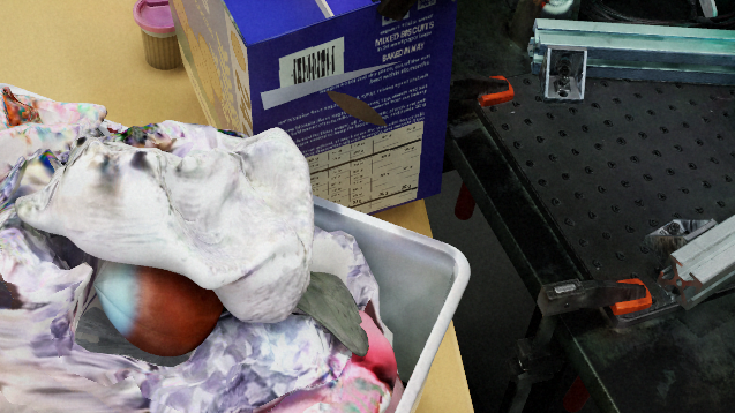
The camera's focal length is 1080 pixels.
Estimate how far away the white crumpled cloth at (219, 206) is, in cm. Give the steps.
Real size ≈ 15.2 cm
Edges: (82, 146), (312, 247)
Size in the image = √((312 - 82)² + (247 - 146)²) = 251 px
Distance from the camera = focal length × real size / size in the image = 1080 × 15.2 / 251 = 65.4 cm
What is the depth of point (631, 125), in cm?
106.3
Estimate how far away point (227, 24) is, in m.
0.72
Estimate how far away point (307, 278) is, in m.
0.69
